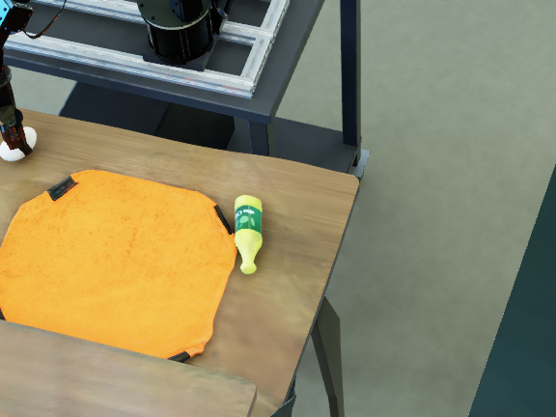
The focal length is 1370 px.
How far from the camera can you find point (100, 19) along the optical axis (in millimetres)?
1943

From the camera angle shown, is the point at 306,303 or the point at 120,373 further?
the point at 306,303

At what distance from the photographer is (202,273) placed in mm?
1694

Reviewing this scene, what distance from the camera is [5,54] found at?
6.276 feet

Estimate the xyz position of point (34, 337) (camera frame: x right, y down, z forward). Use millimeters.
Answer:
(-268, 142, 1506)

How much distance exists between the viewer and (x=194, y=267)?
1700mm

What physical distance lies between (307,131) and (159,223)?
85.9 centimetres

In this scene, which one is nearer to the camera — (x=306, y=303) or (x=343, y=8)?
(x=306, y=303)

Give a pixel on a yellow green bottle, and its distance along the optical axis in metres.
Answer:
[252, 219], 1.702 metres

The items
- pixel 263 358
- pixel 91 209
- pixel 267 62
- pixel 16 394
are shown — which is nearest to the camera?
pixel 16 394

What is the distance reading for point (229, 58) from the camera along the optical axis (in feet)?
6.19

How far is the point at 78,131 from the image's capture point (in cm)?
184.2

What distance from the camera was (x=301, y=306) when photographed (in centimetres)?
166.1

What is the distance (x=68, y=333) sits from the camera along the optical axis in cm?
165.2

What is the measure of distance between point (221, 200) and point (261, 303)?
0.545 feet

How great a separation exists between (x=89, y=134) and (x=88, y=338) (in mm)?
319

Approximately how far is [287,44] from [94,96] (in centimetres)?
43.3

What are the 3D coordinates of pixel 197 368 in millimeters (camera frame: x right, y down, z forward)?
(-86, 171, 1473)
